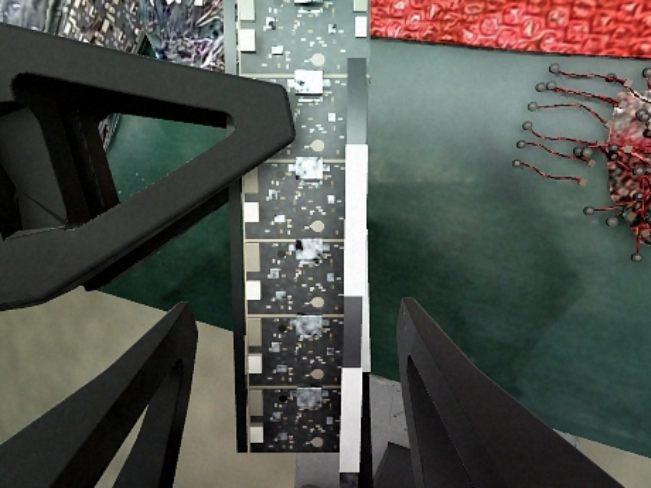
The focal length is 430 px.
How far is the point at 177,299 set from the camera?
1.132ft

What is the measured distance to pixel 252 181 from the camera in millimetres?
119

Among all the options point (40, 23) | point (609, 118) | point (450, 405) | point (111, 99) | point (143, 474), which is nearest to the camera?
point (450, 405)

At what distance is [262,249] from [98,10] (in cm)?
31.6

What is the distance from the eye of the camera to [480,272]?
255 mm

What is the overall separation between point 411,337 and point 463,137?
177 mm

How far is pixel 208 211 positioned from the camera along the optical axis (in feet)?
0.40

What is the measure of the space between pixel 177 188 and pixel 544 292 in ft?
0.70

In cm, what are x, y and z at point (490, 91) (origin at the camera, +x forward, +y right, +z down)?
(24.1, 9.1, -8.4)

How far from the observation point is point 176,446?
10.7 centimetres

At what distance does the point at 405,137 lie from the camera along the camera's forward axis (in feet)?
0.86

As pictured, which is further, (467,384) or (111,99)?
(111,99)

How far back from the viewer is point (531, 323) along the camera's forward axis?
0.25m

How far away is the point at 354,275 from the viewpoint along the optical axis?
11.6cm

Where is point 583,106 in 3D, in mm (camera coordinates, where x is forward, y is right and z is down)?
(223, 131, -70)

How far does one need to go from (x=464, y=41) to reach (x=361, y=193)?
0.561 feet

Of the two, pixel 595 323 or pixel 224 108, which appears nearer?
pixel 224 108
